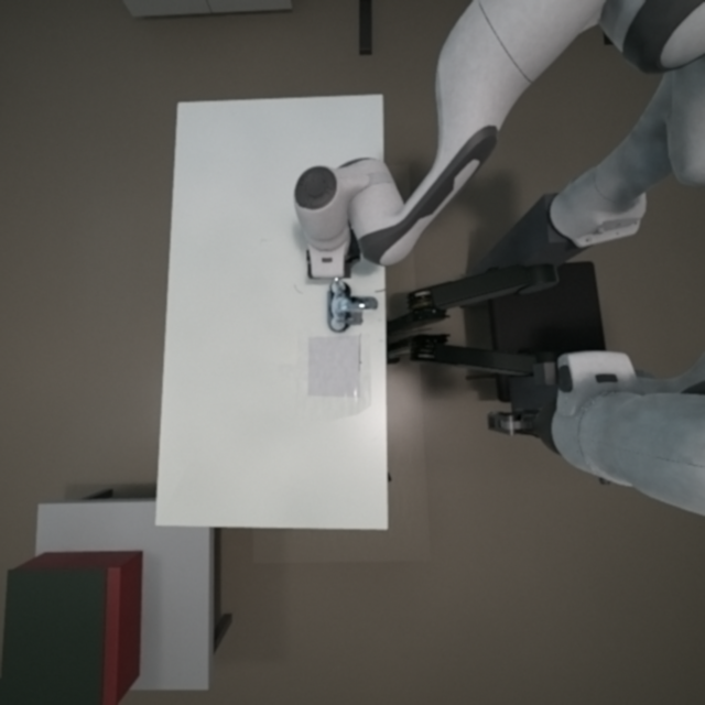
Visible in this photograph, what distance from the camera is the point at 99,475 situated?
1.582m

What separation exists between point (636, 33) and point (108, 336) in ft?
6.747

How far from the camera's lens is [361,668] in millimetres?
1450

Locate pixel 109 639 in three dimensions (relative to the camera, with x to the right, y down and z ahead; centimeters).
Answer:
(-84.0, 99.2, 109.6)

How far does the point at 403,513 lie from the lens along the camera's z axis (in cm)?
150.4

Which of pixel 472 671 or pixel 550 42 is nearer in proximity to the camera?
pixel 550 42

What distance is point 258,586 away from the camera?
1.501 metres

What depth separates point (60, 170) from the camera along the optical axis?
5.732 feet

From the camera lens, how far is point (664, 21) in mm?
296

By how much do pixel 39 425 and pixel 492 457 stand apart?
2.275m

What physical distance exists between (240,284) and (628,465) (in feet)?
2.856

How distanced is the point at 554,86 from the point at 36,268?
2.918 metres

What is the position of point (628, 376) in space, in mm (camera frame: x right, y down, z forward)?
(288, 25, 331)

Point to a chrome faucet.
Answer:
[346, 305]

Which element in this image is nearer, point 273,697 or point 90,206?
point 273,697

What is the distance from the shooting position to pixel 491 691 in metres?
1.419

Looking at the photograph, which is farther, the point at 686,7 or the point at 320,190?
the point at 320,190

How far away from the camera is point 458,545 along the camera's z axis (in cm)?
148.2
